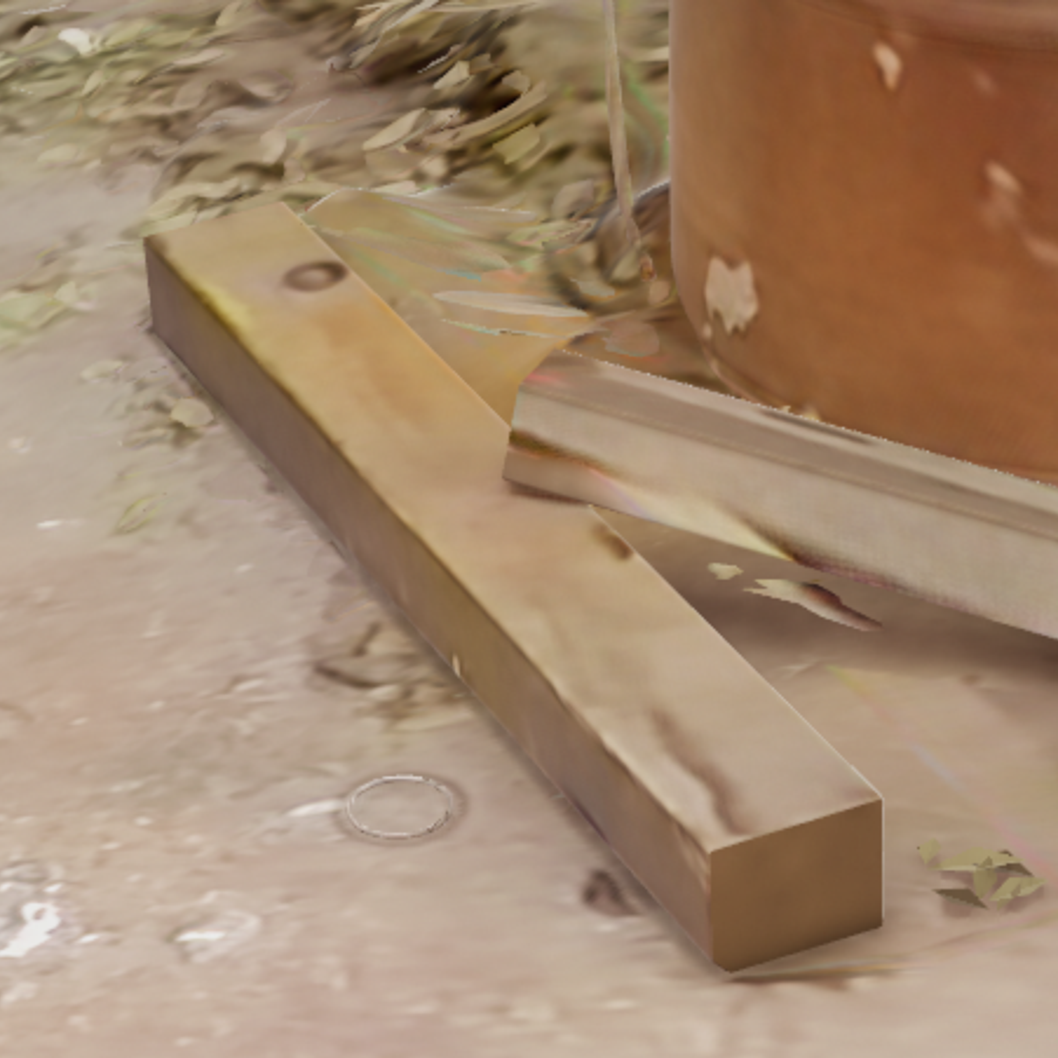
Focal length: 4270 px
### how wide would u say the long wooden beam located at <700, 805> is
0.12 meters

